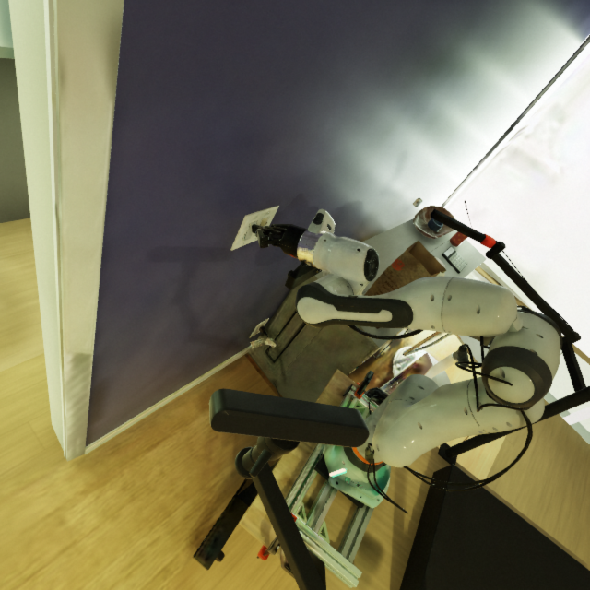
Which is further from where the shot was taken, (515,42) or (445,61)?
(515,42)

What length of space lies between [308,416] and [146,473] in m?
1.570

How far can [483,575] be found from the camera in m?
1.060

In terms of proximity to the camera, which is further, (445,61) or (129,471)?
(129,471)

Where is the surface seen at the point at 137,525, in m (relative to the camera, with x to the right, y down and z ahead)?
(-0.627, 0.921, 1.557)

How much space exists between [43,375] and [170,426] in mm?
597

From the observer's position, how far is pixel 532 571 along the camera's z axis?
1122 millimetres

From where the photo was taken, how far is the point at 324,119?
2.880 feet

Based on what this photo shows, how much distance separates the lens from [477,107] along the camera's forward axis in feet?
5.267

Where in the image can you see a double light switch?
(257, 218)

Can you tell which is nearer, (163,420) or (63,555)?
(63,555)

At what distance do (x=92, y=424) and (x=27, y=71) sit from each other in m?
1.230

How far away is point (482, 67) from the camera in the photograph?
1.292m

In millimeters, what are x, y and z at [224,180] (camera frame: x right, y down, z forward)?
(-144, -235, 798)

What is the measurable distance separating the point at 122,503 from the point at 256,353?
0.933 m

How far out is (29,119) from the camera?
586 mm

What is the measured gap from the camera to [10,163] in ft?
6.095

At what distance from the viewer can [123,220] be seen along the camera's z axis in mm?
689
